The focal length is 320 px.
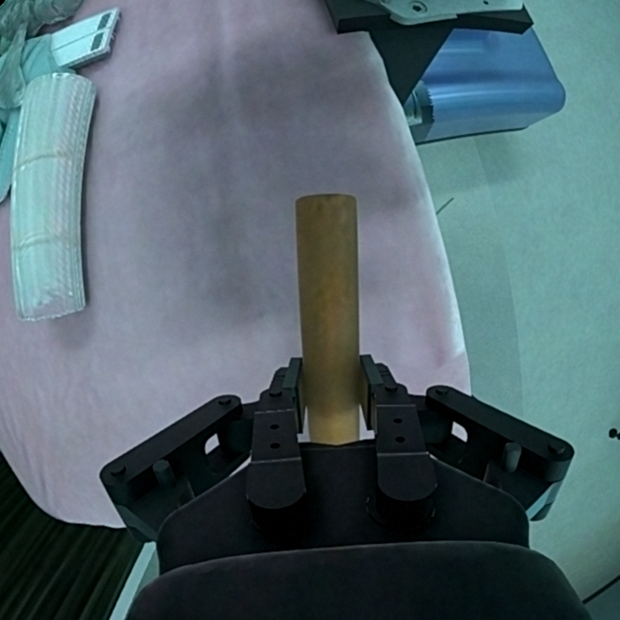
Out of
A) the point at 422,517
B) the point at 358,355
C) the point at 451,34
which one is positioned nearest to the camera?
the point at 422,517

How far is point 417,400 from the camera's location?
0.361 ft

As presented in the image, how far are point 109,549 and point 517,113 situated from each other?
68.81 inches

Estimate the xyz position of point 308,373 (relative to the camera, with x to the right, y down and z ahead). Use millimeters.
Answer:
(-1, 28, 139)

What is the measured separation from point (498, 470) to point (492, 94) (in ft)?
2.419

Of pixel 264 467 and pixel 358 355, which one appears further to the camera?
pixel 358 355

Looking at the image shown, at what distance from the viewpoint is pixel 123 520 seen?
0.065 meters

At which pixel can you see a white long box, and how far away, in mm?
[98,52], 191 mm

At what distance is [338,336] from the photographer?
12.9cm

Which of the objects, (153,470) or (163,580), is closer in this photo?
(163,580)

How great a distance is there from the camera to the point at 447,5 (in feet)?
0.539

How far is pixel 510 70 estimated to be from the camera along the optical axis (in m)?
0.477

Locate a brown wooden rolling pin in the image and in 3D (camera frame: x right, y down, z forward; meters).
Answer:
[324,302], at (0.006, -0.003, 0.126)

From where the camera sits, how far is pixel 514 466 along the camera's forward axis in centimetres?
6.6

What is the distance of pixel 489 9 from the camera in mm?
161

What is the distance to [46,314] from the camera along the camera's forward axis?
0.203 meters

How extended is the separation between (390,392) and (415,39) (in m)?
0.350

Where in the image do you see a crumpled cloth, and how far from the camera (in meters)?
(8, 178), 0.224 meters

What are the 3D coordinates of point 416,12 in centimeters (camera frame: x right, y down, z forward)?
(8.1, -25.3, 17.1)

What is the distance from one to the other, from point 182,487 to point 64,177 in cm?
26.9
